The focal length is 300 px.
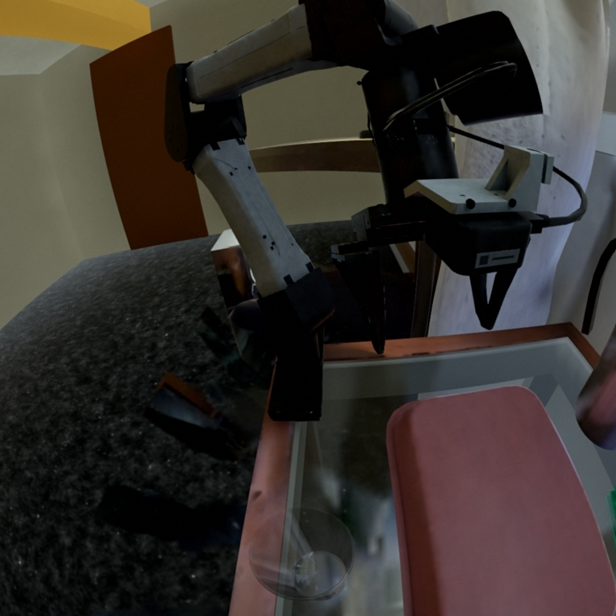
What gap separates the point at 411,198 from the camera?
0.18 m

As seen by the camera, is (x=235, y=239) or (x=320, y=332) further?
(x=235, y=239)

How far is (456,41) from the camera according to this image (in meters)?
0.12

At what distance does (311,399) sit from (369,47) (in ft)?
1.24

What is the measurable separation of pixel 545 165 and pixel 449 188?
0.05 m

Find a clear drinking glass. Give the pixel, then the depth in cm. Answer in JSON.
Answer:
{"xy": [310, 555], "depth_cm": 21.9}

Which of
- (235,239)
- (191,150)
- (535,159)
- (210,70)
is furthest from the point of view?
(235,239)

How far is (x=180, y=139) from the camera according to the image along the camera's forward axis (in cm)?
29.7

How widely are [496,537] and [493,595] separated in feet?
0.19

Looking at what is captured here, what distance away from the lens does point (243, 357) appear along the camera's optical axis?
109.1 centimetres

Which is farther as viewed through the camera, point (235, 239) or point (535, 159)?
point (235, 239)

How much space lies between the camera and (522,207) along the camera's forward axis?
110 mm

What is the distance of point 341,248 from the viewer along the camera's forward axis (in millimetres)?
190

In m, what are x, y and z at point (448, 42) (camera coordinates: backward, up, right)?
(-0.123, 0.167, 0.089)

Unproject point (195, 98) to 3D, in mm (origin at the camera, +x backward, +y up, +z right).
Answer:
(-267, 235, -127)

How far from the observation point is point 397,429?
0.34m

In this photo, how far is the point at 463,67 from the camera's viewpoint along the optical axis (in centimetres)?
12.2

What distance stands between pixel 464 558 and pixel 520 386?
23.8 cm
